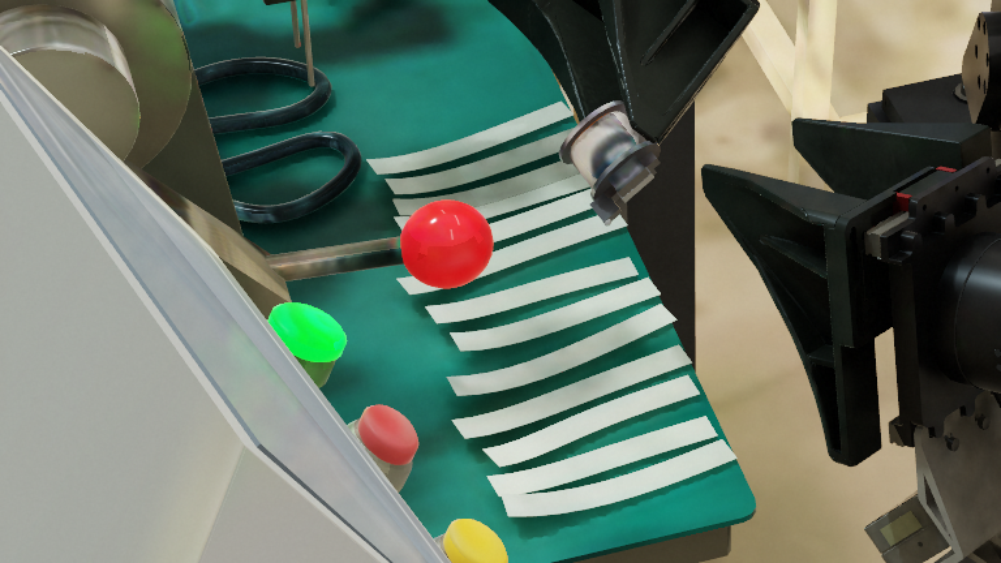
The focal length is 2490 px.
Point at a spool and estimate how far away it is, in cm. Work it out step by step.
Position in the image: (608, 138)
Edge pixels: (579, 122), (637, 191)
Size in pixels = sqrt((637 - 579)**2 + (191 - 122)**2) = 90 px
Physical size ~ 3.6 cm
Depth = focal length * physical size / size in pixels = 2490 * 3.6 / 90 = 99.6 cm
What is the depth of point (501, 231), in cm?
110.3
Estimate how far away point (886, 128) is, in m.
0.956
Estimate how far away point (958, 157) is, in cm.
93.4
